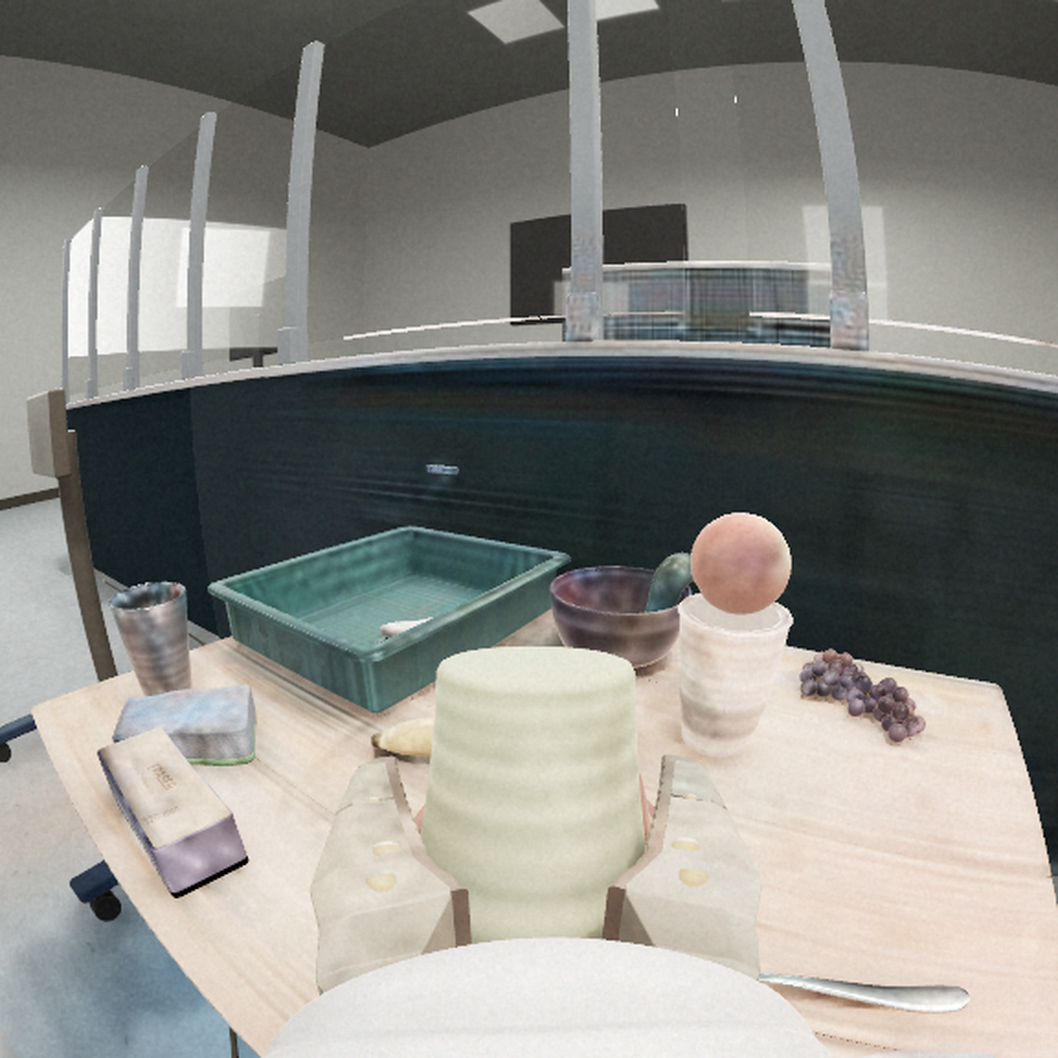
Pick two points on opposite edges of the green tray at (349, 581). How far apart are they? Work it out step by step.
True size ~ 33.2 cm
Opposite edges: (263, 657), (558, 569)
Size in the image = sqrt((558 - 263)**2 + (657 - 569)**2) = 308 px
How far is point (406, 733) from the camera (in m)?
0.397
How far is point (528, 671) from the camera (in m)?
0.157
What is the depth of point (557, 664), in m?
0.167
